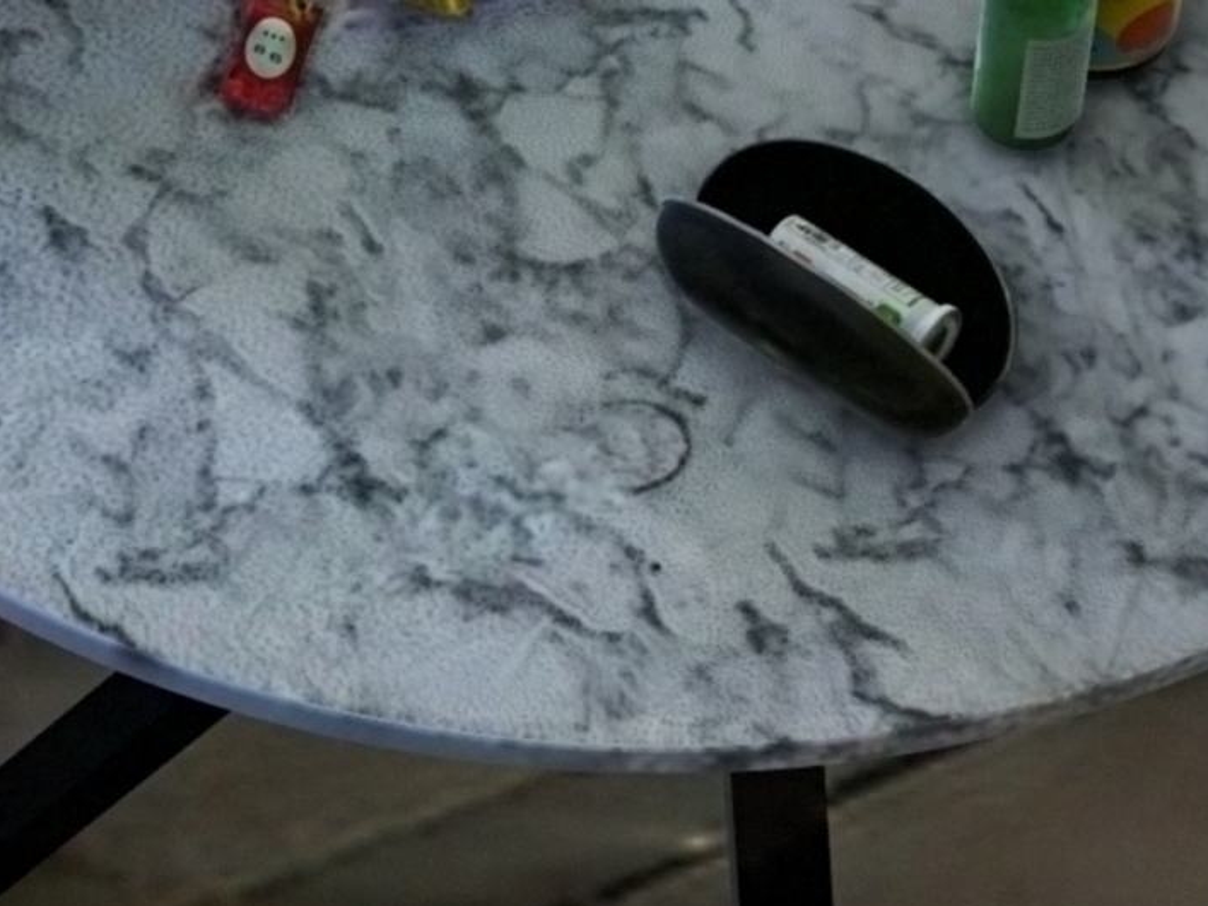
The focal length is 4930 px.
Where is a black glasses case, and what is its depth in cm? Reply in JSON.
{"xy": [749, 180], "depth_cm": 213.9}
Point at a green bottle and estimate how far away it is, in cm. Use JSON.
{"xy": [1037, 50], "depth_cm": 212.1}
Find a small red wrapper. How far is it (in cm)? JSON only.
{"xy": [272, 28], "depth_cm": 220.3}
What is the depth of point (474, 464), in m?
2.07
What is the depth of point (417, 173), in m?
2.17
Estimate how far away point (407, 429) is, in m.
2.08
